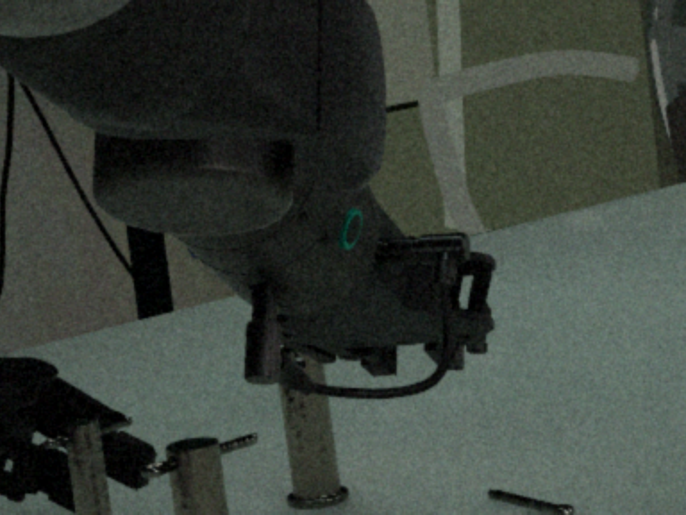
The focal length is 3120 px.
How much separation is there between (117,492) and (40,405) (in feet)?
0.266

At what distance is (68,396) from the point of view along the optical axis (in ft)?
4.217

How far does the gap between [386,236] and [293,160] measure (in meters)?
0.142

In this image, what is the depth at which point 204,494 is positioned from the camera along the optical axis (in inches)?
44.03

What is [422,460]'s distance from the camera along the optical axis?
1.326 meters

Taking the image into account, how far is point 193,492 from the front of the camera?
1.118 metres

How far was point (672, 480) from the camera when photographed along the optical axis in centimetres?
123.9

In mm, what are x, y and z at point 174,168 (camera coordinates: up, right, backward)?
(25, -48, -894)

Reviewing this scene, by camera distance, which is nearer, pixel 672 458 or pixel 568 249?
pixel 672 458

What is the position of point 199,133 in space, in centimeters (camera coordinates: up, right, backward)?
(3.4, -3.9, -85.8)

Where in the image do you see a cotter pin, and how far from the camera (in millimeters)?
[527, 501], 1224 millimeters

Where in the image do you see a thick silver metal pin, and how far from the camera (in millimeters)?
[315,472], 1267 millimeters

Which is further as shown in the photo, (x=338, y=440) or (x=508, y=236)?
(x=508, y=236)

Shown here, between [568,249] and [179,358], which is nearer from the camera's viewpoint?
[179,358]

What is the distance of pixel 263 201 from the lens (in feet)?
2.995

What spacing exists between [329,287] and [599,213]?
886mm

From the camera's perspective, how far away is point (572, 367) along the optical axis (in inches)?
57.78

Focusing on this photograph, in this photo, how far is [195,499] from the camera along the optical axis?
111.8 centimetres

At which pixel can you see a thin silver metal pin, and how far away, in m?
(90, 483), 1.187 m

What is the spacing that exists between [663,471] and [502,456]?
0.279 ft
